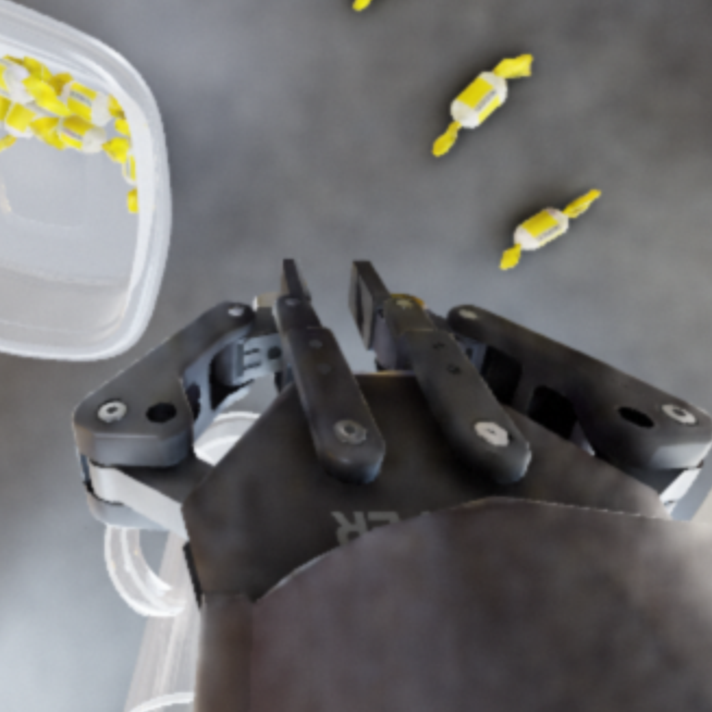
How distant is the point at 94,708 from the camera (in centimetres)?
55.9

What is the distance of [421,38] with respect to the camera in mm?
185

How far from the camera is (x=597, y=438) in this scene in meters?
0.11

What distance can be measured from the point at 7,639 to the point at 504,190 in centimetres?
67.1

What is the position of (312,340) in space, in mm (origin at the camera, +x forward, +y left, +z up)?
(99, 14, 7)

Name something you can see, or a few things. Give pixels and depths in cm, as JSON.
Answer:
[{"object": "clear lunch box", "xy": [81, 260], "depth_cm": 21.7}]

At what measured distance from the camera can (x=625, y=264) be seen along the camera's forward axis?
11.18 inches

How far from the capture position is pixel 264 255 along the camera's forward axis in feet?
0.79

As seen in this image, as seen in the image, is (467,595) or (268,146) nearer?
(467,595)

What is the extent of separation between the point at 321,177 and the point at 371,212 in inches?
1.45

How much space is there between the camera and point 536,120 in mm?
222

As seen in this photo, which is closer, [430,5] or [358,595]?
[358,595]

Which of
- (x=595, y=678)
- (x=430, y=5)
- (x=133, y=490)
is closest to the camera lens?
(x=595, y=678)

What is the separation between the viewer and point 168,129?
0.18 meters

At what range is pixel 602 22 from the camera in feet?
0.65

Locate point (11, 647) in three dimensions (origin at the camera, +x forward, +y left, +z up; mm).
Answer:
(469, 411, -322)

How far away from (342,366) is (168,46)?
0.20 meters

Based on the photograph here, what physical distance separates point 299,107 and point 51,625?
58.4 cm
